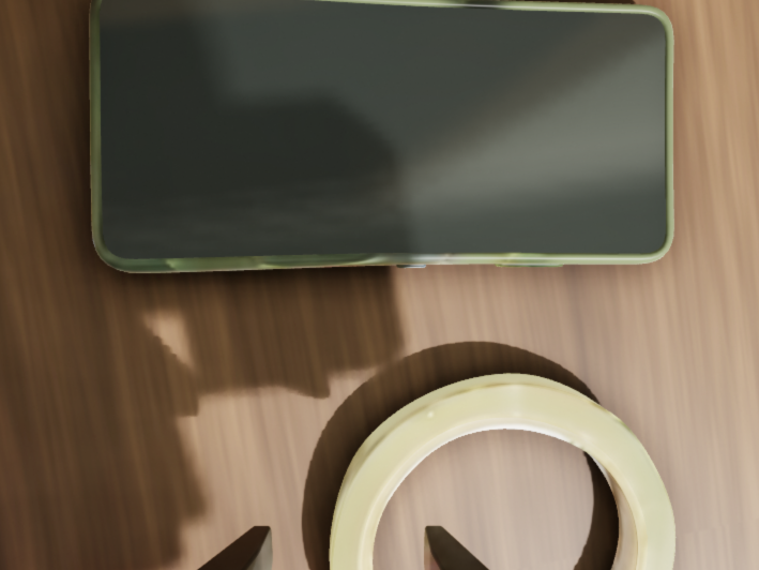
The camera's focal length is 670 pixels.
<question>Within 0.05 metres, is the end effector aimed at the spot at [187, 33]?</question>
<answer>no</answer>
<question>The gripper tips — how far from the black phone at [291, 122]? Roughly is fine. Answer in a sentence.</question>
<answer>The Euclidean distance from the gripper fingertips to the black phone is 0.11 metres.</answer>
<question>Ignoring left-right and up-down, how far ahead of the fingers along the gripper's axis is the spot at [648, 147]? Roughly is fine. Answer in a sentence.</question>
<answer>The forward offset of the spot at [648, 147] from the gripper's fingertips along the tool axis is 0.07 metres.</answer>
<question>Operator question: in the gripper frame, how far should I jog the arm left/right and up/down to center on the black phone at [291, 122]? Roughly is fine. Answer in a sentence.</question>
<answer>The alignment correction needed for the black phone at [291, 122] in gripper coordinates is 0.02 metres left and 0.09 metres up.</answer>
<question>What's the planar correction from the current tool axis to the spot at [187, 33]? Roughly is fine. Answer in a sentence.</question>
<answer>To center the spot at [187, 33] on the tool axis, the gripper moves 0.04 metres left and 0.11 metres up.</answer>
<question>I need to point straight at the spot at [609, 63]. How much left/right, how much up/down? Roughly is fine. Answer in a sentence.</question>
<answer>Before approaching the spot at [609, 63], the arm must first move 0.07 metres right and 0.11 metres up.</answer>
